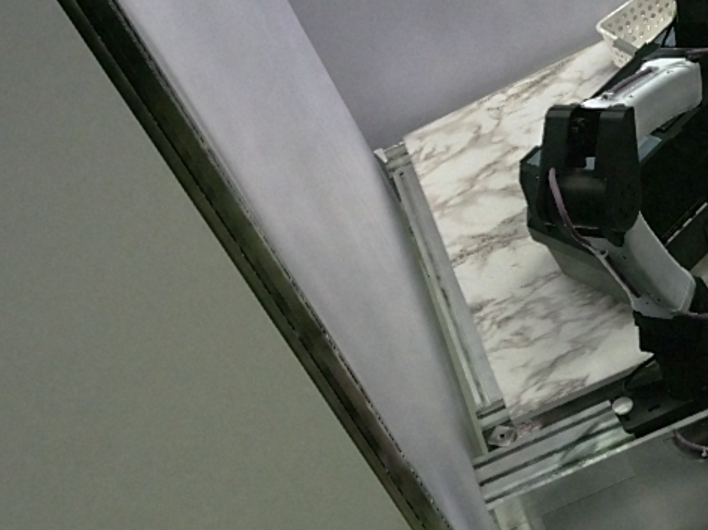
Tell me how far into the scene the spot at column 371, row 21 sits, measured from the camera. Answer in meters. Answer: Approximately 2.16 m
Can you measure the spot at column 496, row 364 to the spot at column 596, row 485 (meters)? Answer: Approximately 0.27 m
the camera and the spot at column 536, row 461 less than 0.8 m apart? Answer: Nope
